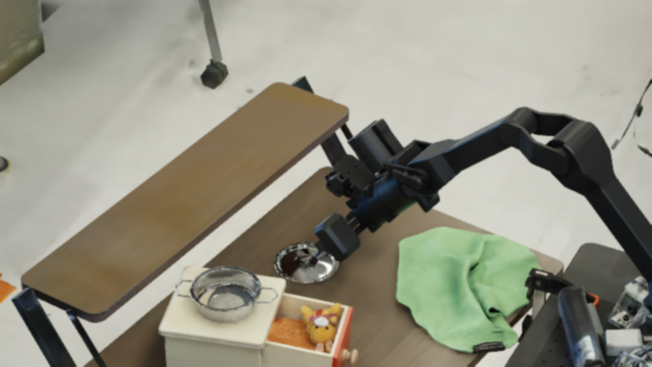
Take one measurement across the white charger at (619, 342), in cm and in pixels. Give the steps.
Real size ≈ 5.3 cm
Opposite edges: (604, 343), (642, 341)
Size in the image = √((642 − 604)² + (343 − 341)²) = 38 px
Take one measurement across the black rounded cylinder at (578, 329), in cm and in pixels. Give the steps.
Real size ≈ 4.9 cm
Opposite edges: (566, 333), (600, 323)
Size in the image = √((600 − 566)² + (333 − 323)²) = 35 px
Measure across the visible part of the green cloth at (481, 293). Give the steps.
Real size ≈ 20.0 cm
Opposite edges: (397, 280), (530, 301)
Size in the image = √((530 − 397)² + (301 − 280)²) = 135 px
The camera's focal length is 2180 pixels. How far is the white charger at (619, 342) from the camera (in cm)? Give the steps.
Depth = focal length × real size / size in the image = 2180 × 5.3 / 38 = 304.1 cm
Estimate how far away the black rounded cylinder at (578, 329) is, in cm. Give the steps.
Depth = focal length × real size / size in the image = 2180 × 4.9 / 35 = 305.2 cm
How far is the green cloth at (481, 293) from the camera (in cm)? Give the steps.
Depth = focal length × real size / size in the image = 2180 × 20.0 / 135 = 323.0 cm
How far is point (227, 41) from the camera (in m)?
5.11
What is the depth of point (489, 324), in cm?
316.1
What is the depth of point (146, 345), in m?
3.15
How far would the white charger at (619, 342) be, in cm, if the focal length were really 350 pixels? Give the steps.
Depth = focal length × real size / size in the image = 350 × 5.3 / 38 = 48.8 cm
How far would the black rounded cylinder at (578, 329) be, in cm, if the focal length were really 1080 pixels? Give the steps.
Depth = focal length × real size / size in the image = 1080 × 4.9 / 35 = 151.2 cm
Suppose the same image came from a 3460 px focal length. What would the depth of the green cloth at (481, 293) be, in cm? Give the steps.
Depth = focal length × real size / size in the image = 3460 × 20.0 / 135 = 512.6 cm
